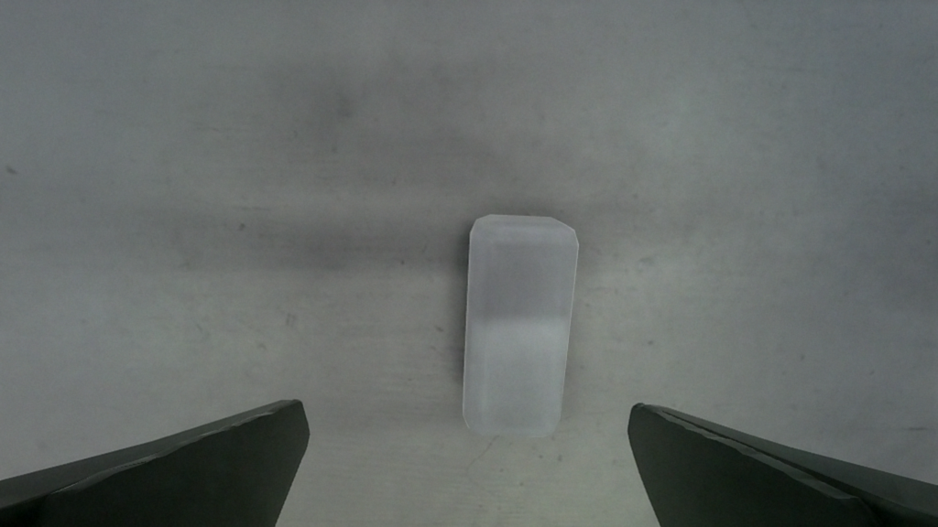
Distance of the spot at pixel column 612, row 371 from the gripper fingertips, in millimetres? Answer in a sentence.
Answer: Measured from the fingertips, the spot at pixel column 612, row 371 is 116 millimetres away.
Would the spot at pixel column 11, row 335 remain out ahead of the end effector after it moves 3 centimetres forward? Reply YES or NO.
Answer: YES.
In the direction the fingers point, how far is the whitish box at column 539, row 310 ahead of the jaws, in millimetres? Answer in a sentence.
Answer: Projected onto the approach axis, the distance from the fingertips to the whitish box at column 539, row 310 comes to 50 millimetres.
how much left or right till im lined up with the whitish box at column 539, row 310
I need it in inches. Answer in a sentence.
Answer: The left/right gap between the gripper fingers and the whitish box at column 539, row 310 measures 1.0 inches right.
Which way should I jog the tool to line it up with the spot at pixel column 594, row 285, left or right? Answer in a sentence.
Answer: With the gripper as reference, the spot at pixel column 594, row 285 sits to the right.
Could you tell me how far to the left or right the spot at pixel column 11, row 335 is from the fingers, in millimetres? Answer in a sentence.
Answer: The side offset from the fingertips to the spot at pixel column 11, row 335 works out to 208 millimetres left.
